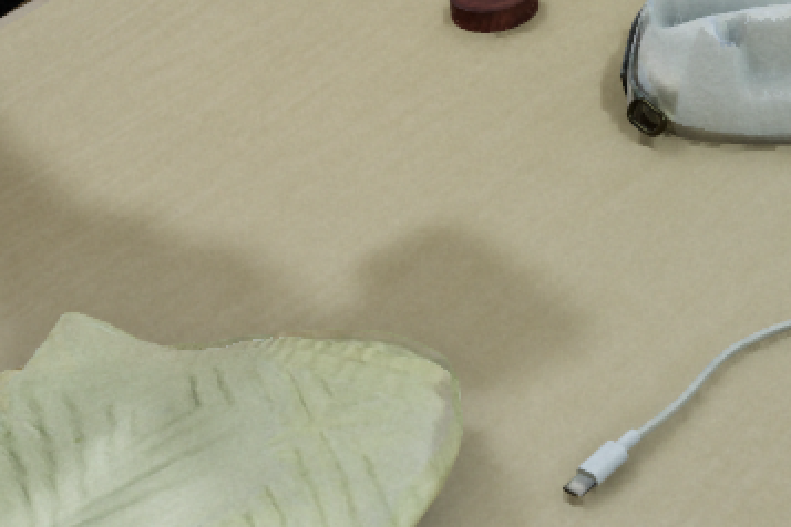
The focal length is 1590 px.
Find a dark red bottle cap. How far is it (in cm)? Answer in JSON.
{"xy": [495, 1], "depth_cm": 72.0}
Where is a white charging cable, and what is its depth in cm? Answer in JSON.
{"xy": [577, 486], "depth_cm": 48.2}
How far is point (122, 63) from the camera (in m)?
0.761
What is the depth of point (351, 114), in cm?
68.7
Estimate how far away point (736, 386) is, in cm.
51.1
